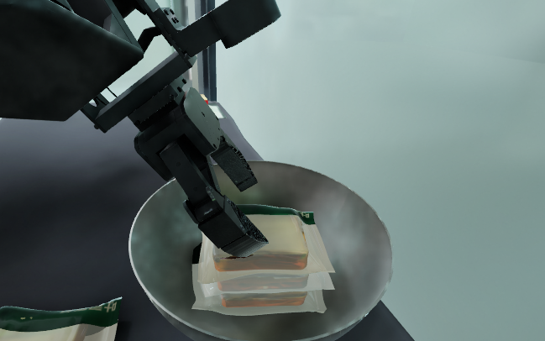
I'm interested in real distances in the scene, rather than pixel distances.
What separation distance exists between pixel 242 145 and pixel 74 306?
0.56 meters

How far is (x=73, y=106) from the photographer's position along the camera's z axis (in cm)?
17.6

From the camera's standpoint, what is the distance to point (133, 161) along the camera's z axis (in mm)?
685

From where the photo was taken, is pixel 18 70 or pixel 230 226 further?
pixel 230 226

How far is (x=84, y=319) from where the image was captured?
1.003 feet

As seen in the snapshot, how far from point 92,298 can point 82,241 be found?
124 millimetres

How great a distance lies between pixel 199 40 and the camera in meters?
0.21

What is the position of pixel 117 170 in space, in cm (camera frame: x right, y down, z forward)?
(-36.6, -0.1, 64.5)

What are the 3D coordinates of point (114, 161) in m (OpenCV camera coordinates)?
(-0.392, -0.021, 0.677)

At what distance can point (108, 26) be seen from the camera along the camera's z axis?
15.4 centimetres

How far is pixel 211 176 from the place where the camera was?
0.23m

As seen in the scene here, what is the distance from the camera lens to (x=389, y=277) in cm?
26.7

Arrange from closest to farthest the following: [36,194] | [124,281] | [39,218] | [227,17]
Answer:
[227,17] < [124,281] < [39,218] < [36,194]

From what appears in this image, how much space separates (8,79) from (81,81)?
0.121 feet

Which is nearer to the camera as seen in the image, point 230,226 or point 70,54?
point 70,54

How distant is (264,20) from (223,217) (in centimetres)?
14.7

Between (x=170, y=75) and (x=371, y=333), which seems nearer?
(x=170, y=75)

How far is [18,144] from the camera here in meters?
0.71

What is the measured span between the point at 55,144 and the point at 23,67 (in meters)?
0.77

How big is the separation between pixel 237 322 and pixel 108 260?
22.8 cm

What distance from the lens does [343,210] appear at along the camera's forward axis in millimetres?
404

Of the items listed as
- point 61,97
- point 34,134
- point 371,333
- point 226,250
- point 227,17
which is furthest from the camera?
point 34,134

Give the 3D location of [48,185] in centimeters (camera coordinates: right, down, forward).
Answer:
(-47.5, 3.1, 56.8)
